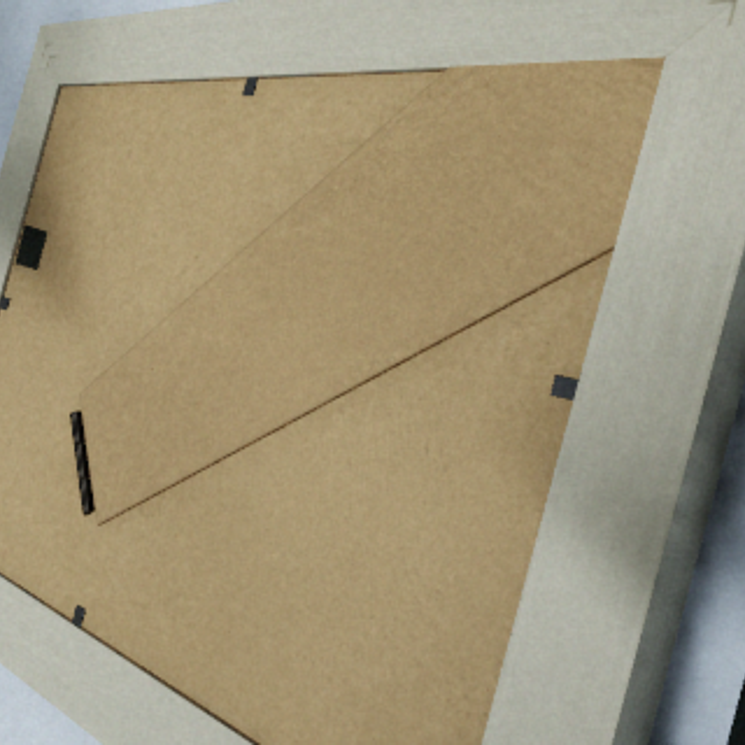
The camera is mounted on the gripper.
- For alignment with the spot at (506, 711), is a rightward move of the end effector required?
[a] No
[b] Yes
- b
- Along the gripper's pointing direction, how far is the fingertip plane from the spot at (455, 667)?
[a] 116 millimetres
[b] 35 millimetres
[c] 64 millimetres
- c
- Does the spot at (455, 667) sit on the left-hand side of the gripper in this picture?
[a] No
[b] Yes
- a
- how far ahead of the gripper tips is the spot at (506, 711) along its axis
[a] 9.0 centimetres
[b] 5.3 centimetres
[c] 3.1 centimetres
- b
